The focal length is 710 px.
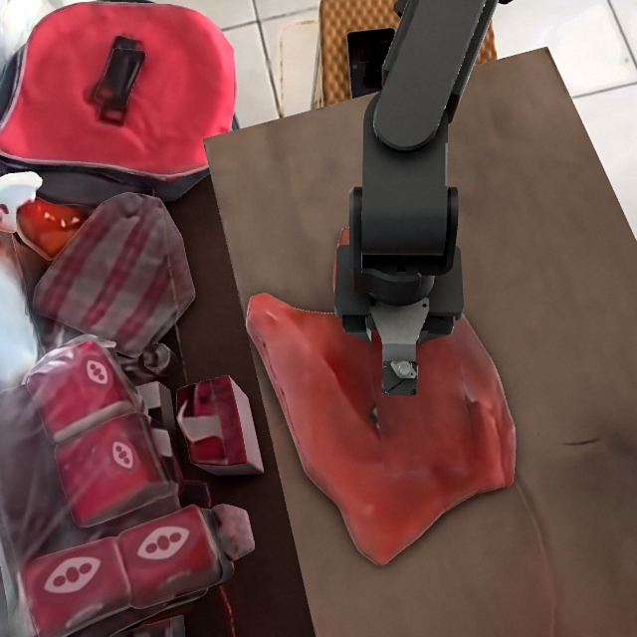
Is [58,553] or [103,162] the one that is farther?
[103,162]

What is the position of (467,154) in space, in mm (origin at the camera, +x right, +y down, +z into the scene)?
(156, -172, 743)

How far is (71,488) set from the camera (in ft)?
2.715

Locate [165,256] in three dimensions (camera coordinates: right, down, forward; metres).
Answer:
(-0.225, -0.092, 1.043)

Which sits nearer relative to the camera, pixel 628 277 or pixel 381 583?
pixel 381 583

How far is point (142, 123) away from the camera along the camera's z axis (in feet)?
3.294

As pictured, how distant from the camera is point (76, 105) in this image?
102.1 centimetres

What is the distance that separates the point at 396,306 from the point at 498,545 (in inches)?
9.33

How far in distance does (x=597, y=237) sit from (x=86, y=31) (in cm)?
80.8

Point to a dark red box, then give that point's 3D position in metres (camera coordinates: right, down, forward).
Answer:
[216,430], at (-0.124, 0.136, 0.859)

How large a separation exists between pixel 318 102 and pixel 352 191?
40.03 inches

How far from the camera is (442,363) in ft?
2.147

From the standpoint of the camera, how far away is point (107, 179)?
1063 mm

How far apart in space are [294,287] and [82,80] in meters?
0.549

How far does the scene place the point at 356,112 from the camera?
0.771 metres

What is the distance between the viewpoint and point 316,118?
0.774 metres

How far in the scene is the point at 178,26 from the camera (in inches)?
42.47

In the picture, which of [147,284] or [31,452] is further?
[147,284]
